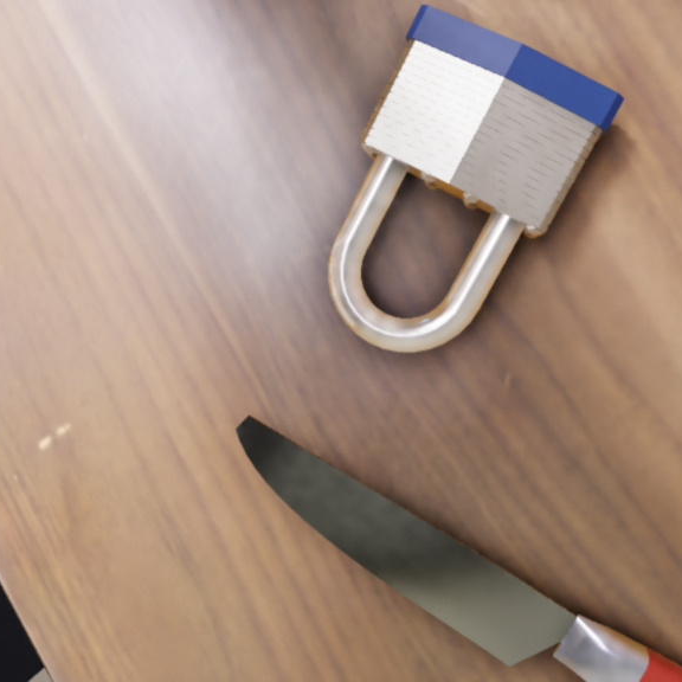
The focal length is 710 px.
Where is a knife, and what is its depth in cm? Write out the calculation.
Position in the image: (477, 607)
Edge pixels: (436, 616), (474, 551)
Apparent span = √((474 - 436)² + (616 - 551)²) = 75 px
Physical span ≈ 2.2 cm
Distance from the camera = focal length · physical span / apparent span = 710 · 2.2 / 75 = 20.8 cm
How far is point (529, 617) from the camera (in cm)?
19.5
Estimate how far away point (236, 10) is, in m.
0.208
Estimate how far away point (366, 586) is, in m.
0.209
